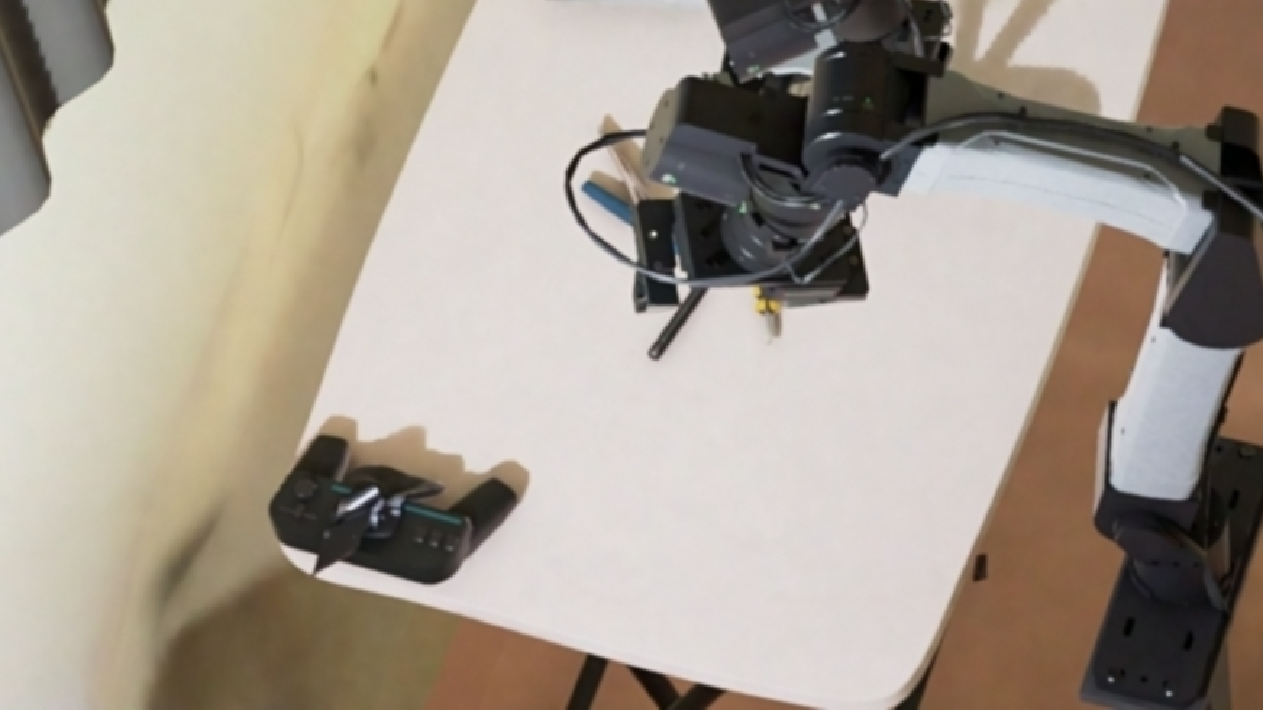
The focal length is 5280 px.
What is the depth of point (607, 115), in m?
3.755
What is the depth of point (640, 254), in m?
3.207
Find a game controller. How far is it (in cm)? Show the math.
Position in the image: (383, 490)
Opposite edges: (275, 493), (480, 546)
Size in pixels = √((480 − 275)² + (546 − 493)²) = 212 px
Physical size ≈ 14.3 cm
Depth = focal length × physical size ÷ size in pixels = 5280 × 14.3 ÷ 212 = 356.2 cm
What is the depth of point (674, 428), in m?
3.591
